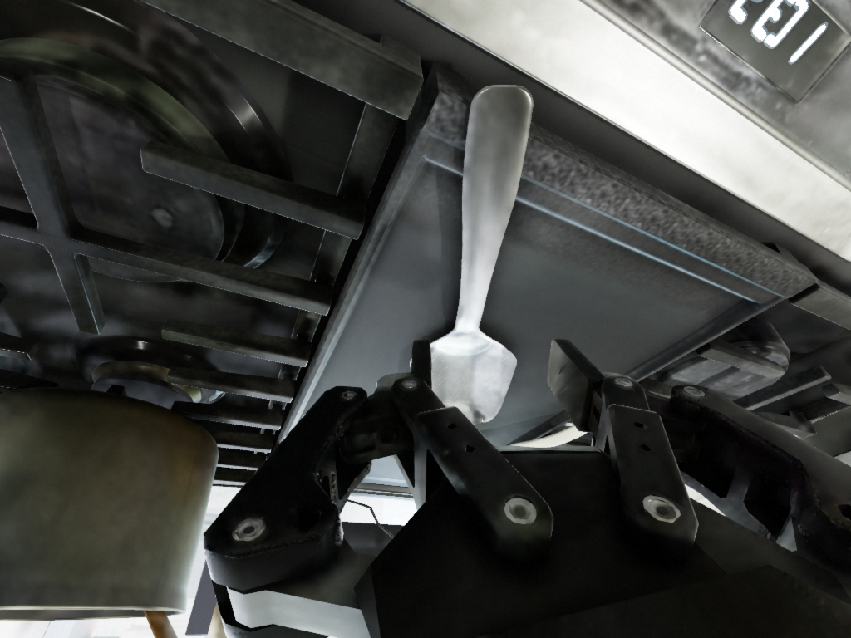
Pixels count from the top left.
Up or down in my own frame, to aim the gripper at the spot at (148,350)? Down.
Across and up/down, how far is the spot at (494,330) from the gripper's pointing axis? Right 0.018 metres, down 0.015 metres.
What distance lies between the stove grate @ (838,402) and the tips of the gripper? 0.425 metres.
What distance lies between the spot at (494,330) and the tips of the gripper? 0.077 metres.
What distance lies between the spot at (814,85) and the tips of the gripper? 0.176 metres.
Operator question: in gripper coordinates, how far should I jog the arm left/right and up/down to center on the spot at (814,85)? Right 0.134 metres, up 0.112 metres.
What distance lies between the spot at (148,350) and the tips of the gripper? 0.317 metres.
